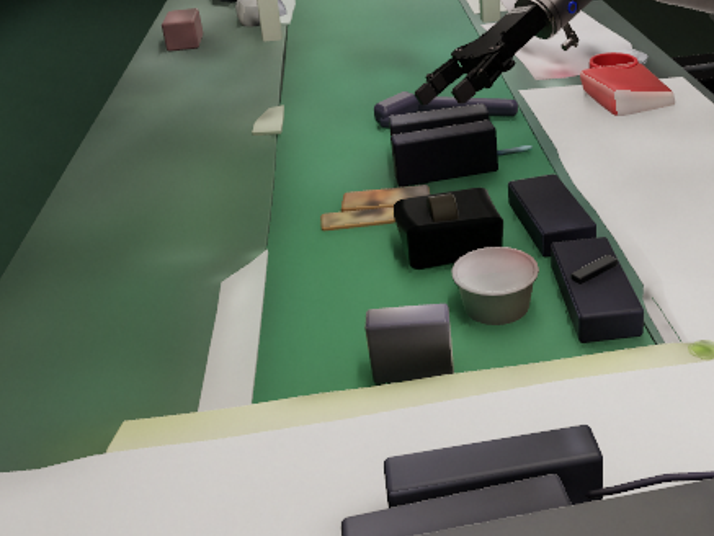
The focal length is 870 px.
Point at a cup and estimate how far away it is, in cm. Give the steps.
Location: (492, 273)
Edge pixels: (457, 285), (532, 285)
Size in pixels = 532 - 457 = 75 px
True size ~ 7.2 cm
Depth = focal length * true size / size in pixels = 870 * 7.2 / 75 = 83.5 cm
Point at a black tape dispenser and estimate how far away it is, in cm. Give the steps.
Location: (425, 242)
Edge pixels: (400, 236), (502, 219)
Size in pixels = sqrt((502 - 400)**2 + (236 - 219)**2) = 103 px
True size ~ 11.3 cm
Depth = focal length * true size / size in pixels = 870 * 11.3 / 103 = 95.4 cm
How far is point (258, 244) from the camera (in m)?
1.020
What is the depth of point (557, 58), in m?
1.543
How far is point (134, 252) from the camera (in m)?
1.021
